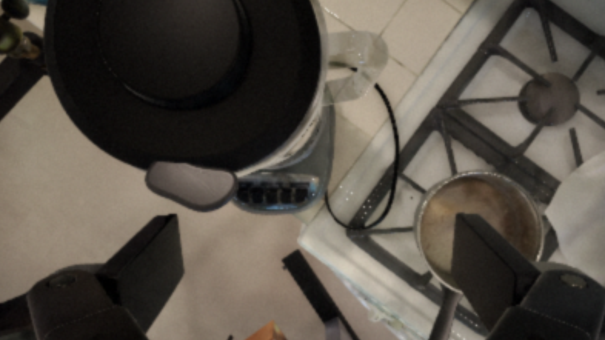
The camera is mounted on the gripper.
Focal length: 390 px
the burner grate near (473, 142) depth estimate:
57 centimeters.
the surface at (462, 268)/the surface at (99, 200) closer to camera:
The surface at (462, 268).
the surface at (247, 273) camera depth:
151 centimeters.
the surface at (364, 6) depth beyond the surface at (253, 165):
36 centimeters.
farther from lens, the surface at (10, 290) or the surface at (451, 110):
The surface at (10, 290).
